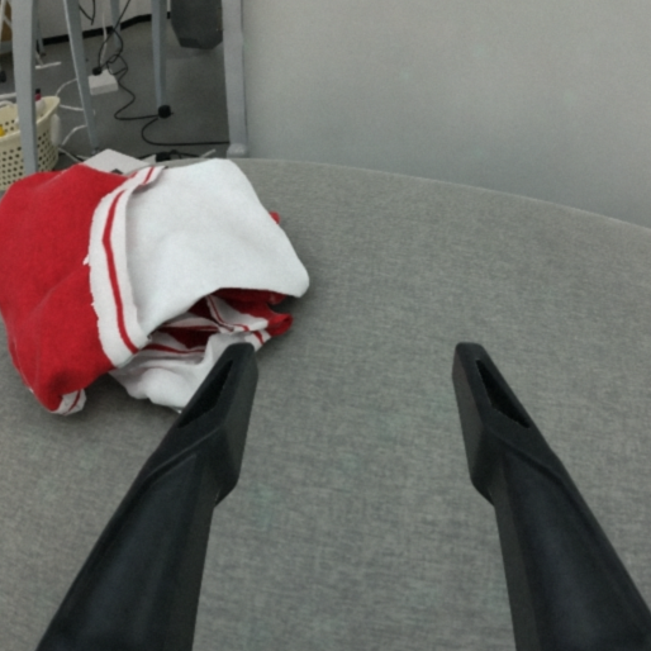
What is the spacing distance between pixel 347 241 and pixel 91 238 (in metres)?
0.162

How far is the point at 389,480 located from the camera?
206 mm

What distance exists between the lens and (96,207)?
0.241m

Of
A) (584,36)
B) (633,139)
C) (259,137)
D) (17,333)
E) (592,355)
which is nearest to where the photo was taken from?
(17,333)

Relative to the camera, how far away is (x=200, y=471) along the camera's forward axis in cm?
7.0

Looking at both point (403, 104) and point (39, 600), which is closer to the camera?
point (39, 600)

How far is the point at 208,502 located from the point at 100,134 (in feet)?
4.958

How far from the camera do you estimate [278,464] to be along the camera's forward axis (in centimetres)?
21.3

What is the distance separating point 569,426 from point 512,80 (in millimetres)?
463

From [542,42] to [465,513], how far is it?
523mm

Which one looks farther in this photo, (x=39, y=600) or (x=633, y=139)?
(x=633, y=139)

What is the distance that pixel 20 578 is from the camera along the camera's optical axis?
0.177 m

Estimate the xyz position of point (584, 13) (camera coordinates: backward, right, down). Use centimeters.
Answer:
(-42.6, 27.4, -35.3)

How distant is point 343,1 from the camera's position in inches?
20.10

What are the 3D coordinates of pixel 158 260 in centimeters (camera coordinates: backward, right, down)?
(-22.2, -7.7, -3.1)

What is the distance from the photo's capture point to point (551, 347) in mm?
254

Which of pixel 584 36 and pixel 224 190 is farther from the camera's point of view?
pixel 584 36

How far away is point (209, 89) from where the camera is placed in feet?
4.938

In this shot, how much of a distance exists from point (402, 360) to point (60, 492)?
0.596 ft

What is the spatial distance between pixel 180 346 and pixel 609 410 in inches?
8.74

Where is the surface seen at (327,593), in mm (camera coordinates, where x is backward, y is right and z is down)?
(-176, -1, 104)

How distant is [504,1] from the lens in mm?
452

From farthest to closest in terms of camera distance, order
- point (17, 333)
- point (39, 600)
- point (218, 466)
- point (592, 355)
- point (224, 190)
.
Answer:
point (224, 190)
point (592, 355)
point (17, 333)
point (39, 600)
point (218, 466)
